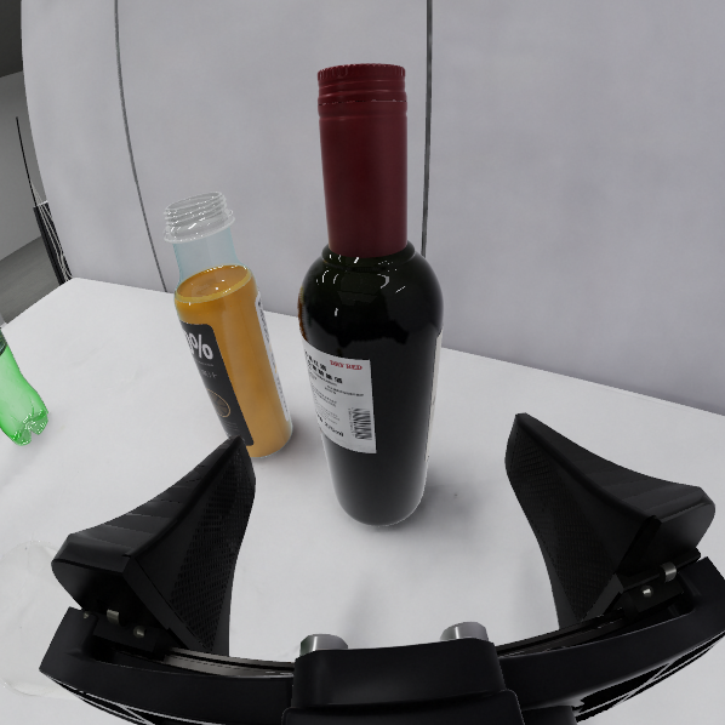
The orange juice bottle at column 215, row 323 and the surface at column 269, row 479: which one is nearer to the camera?
Answer: The orange juice bottle at column 215, row 323.
Tell me the distance from the viewpoint to the surface at column 435, row 334. Answer in meters.
Answer: 0.14 meters.
Hey, which is nearer the camera, the green soda bottle at column 6, row 394 or the wine bottle at column 359, row 357?
Answer: The wine bottle.
Please identify which of the surface at column 530, row 388 and the surface at column 643, row 147 is nearest the camera.
Answer: The surface at column 643, row 147.
Is the surface at column 671, row 577 out past 0.02 meters from the camera?
Answer: Yes.
